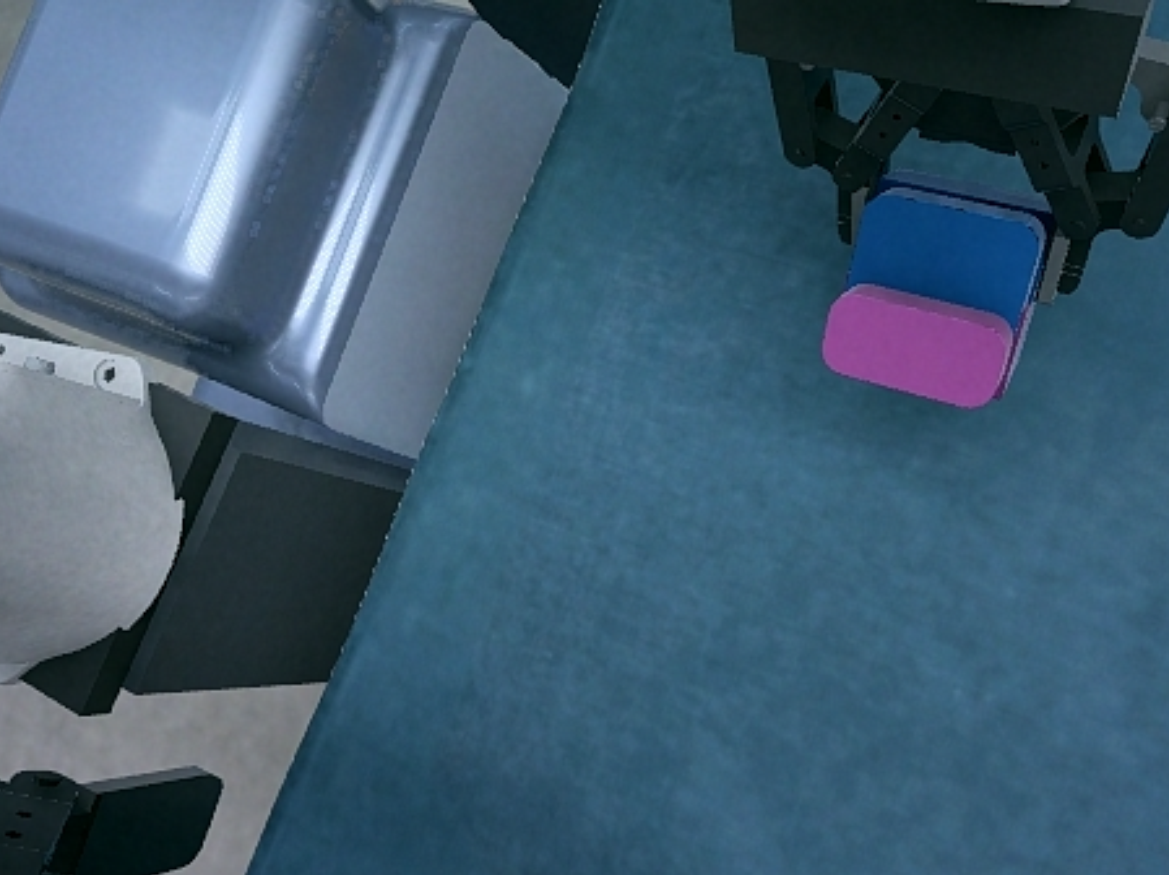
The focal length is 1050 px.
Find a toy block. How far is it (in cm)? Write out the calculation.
Position in the image: (917, 256)
Endpoints: (856, 242), (1038, 284)
Size in pixels = √((1038 - 856)² + (284 - 242)²) = 187 px
Actual size ≈ 6.4 cm
Depth = focal length · actual size / size in pixels = 1050 · 6.4 / 187 = 35.9 cm
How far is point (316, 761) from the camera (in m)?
0.52
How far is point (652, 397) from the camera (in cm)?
49.4
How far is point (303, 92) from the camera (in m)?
0.57
